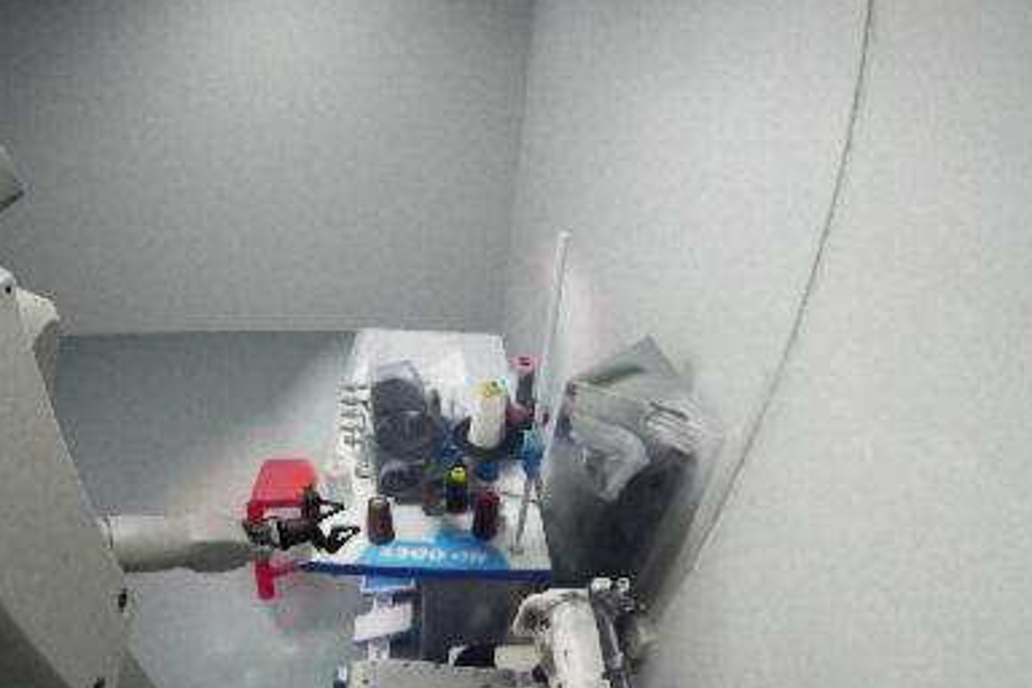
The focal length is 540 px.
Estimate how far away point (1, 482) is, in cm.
31.1
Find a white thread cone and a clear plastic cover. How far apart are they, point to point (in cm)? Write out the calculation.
White thread cone: at (490, 412), depth ≈ 97.4 cm
Clear plastic cover: at (606, 458), depth ≈ 112.3 cm
Difference in the image plane ≈ 27.0 cm
Depth difference = 112.3 - 97.4 = 14.9 cm
Distance = √(difference in the image plane² + depth difference²) = √(27.0² + 14.9²) = 30.8 cm
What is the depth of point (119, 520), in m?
0.80
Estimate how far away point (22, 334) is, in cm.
34.4
